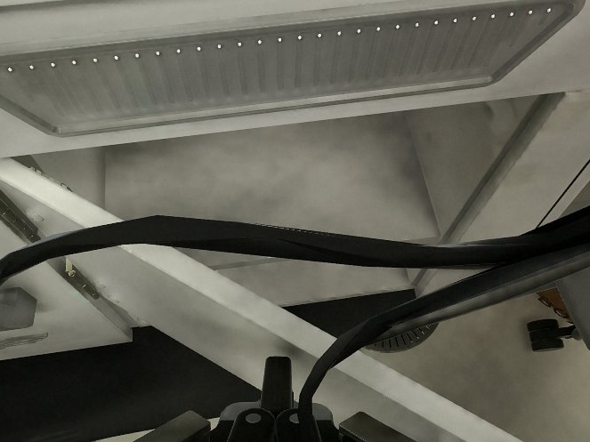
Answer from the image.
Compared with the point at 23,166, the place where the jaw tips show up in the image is lower.
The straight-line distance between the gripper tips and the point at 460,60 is 134 millimeters.
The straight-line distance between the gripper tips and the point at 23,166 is 127 millimeters.
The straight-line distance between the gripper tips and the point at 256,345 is 20 millimeters.
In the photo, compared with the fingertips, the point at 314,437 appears lower.
